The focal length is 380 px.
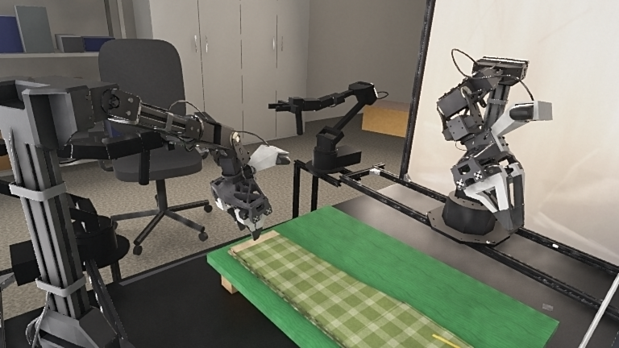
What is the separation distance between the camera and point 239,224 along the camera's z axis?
31.81 inches

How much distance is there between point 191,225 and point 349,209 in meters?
1.41

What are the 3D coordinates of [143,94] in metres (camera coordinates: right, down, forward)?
(-1.007, -0.480, 2.304)

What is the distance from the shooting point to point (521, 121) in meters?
0.57

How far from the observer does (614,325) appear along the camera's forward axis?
75.6 centimetres

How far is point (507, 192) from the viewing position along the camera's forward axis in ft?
1.84

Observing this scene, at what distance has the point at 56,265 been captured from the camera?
41.0 centimetres

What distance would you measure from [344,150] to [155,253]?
1.32 m

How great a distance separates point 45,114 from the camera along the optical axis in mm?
349

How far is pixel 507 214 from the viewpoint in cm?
56.6

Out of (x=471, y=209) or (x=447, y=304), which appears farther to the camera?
(x=471, y=209)

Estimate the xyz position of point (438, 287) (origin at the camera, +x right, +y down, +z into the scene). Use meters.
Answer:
(0.244, 0.215, 0.719)

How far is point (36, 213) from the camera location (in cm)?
38.4

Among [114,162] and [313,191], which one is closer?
[313,191]

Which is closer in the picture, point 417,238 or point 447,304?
point 447,304

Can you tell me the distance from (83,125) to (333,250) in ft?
1.87

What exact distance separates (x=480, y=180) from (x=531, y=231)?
0.63 metres

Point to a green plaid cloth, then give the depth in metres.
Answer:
(317, 293), 0.676 metres
